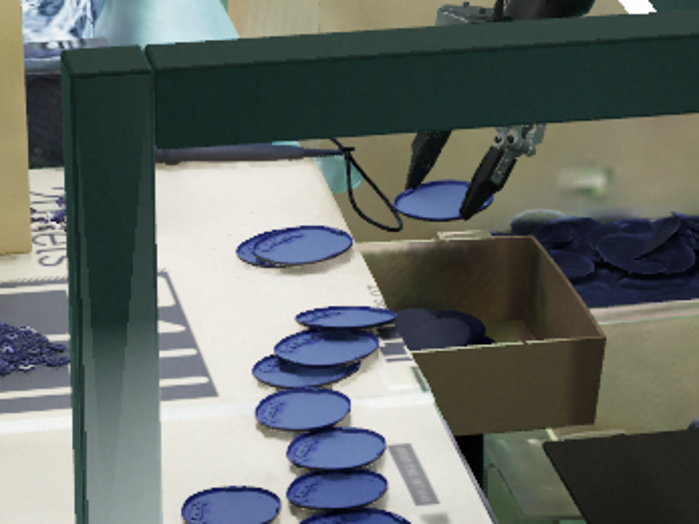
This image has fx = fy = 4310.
Q1. Which of the point at 79,93 or the point at 369,327 is the shorter distance from the camera?
A1. point at 79,93

Q2. What's the camera-distance offset of the point at 43,339 beyond the point at 111,136 in m?
A2. 1.64

Q3. Who's closer to the camera, the point at 556,488 or the point at 301,438?
A3. point at 301,438

Q4. Estimate the distance between the camera and the point at 504,13. Give it in m.
A4. 3.28

Q5. What is the distance between the point at 79,93 and the point at 556,488, measured point to point in m?
A5. 2.63

